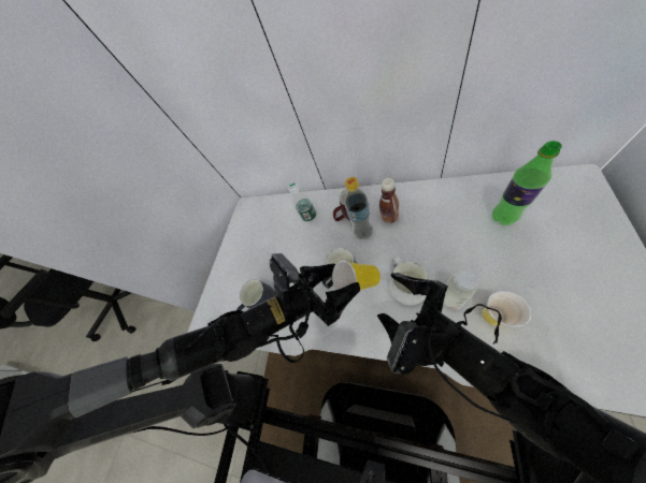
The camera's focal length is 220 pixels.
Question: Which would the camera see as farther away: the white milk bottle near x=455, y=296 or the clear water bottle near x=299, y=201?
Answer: The clear water bottle

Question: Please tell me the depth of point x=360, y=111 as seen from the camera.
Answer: 60 cm

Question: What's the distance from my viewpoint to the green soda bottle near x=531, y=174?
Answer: 48 cm

